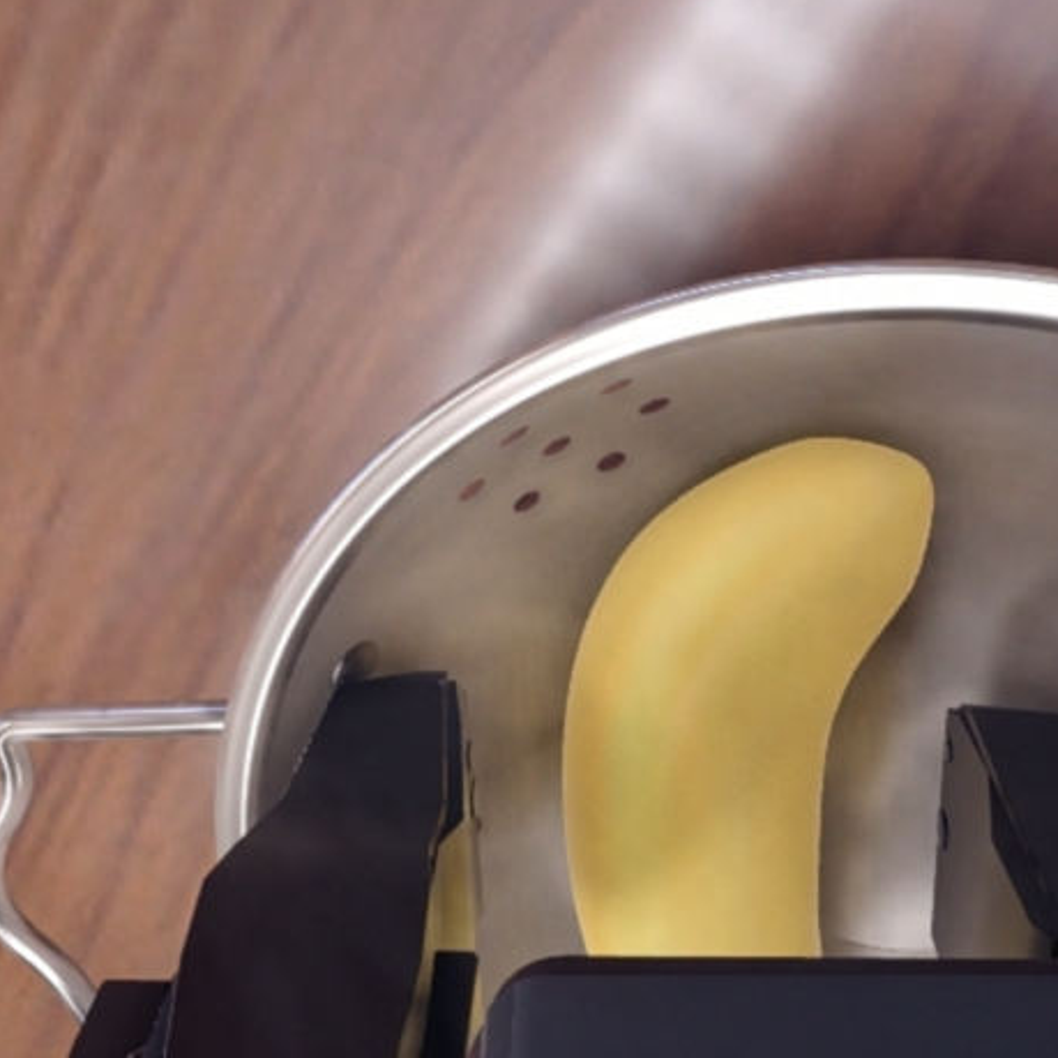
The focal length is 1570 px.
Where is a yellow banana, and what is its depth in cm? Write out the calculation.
Position in the image: (692, 777)
Edge pixels: (576, 658), (832, 724)
Span in the image = √((832 − 576)² + (724 − 658)²) = 264 px
Physical span ≈ 2.1 cm
Depth = focal length × physical span / span in the image = 1570 × 2.1 / 264 = 12.5 cm
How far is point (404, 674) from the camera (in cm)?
12.5
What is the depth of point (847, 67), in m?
0.124
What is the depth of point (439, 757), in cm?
11.3
